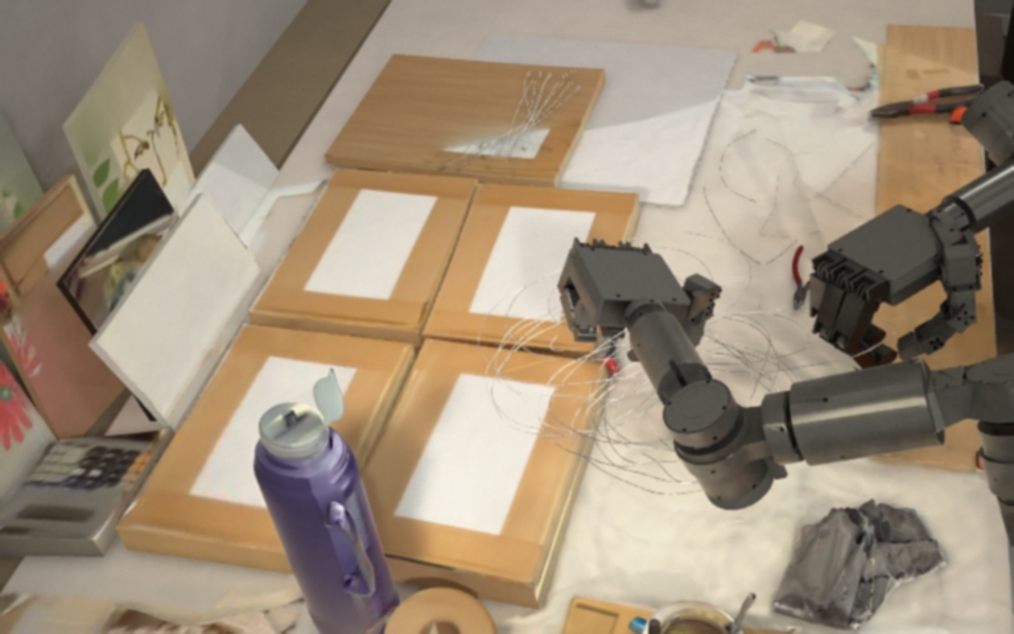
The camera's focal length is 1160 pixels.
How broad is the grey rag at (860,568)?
Somewhere near 0.4 feet.

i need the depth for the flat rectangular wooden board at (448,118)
6.3 feet or so.

